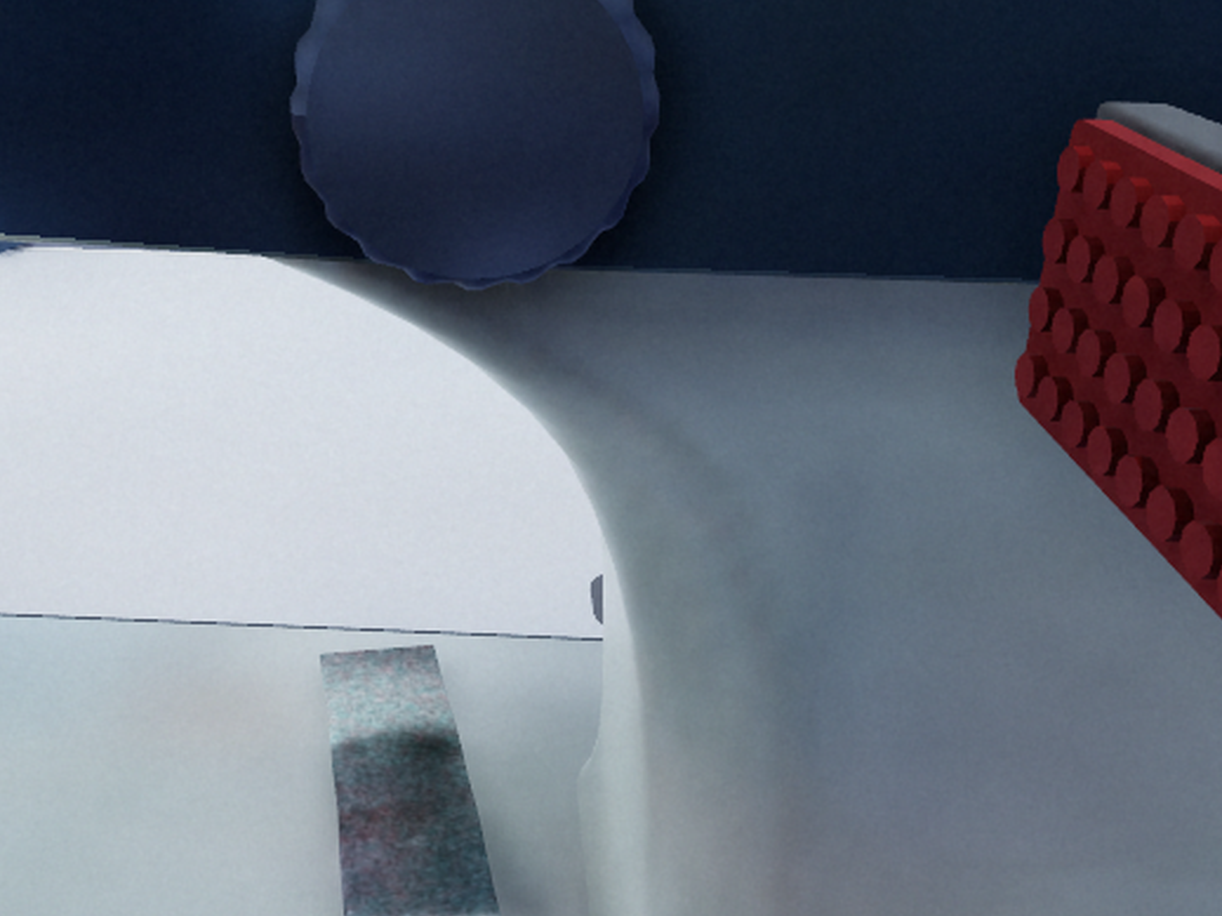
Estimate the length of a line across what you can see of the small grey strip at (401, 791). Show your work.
True span ≈ 2.7 cm
Edges: (336, 799), (470, 783)
Apparent span = sqrt((470 - 336)^2 + (799 - 783)^2) = 135 px
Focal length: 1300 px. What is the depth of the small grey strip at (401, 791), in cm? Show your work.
Distance = focal length * true span / apparent span = 1300 * 2.7 / 135 = 26.0 cm
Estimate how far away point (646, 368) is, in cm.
13.9
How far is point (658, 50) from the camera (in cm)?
12.0
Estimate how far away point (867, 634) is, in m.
0.149
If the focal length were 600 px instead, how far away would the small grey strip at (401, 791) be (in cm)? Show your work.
Distance = focal length * true span / apparent span = 600 * 2.7 / 135 = 12.0 cm
